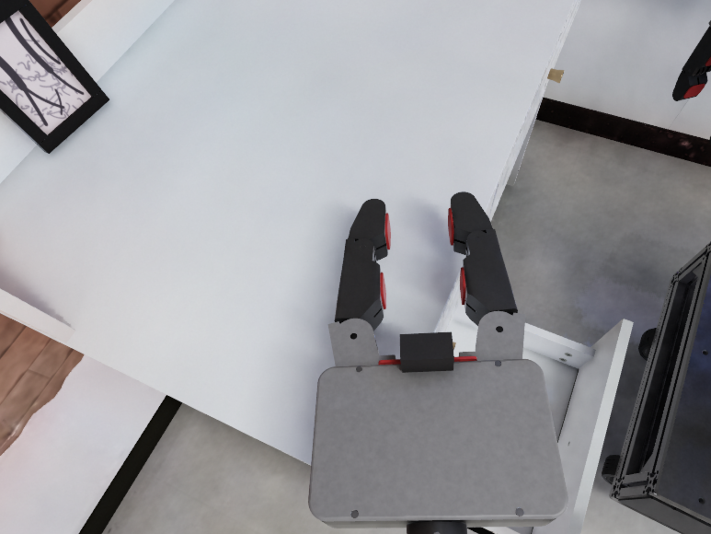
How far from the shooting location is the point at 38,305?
0.544 meters

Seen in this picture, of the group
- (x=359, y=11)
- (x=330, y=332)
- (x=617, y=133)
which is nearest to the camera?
(x=330, y=332)

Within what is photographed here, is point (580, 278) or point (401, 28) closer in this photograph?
point (401, 28)

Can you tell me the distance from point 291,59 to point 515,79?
1.050 feet

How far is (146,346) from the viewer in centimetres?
50.7

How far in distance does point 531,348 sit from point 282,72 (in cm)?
64.6

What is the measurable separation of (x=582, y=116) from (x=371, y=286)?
1.396m

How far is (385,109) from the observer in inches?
25.13

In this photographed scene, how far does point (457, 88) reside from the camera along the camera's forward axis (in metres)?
0.644

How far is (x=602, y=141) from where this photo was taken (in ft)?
5.001

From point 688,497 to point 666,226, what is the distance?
94.0 cm

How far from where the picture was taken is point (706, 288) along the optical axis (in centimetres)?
81.1

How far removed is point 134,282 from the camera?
0.547 metres

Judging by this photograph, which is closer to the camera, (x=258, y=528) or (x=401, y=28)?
(x=401, y=28)

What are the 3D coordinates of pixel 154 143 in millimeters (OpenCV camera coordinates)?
(-266, -163, 647)

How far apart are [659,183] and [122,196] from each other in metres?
1.495

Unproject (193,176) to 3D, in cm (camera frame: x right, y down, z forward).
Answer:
(-20.4, -11.4, 61.3)

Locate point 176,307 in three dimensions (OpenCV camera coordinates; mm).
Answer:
(-197, 46, 526)

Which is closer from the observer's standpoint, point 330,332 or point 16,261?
point 330,332

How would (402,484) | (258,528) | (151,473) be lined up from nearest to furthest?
(402,484) → (258,528) → (151,473)

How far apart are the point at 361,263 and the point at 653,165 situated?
1.430 m

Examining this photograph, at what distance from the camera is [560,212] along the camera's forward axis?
1410 mm

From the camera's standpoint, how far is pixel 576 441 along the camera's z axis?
0.700 m
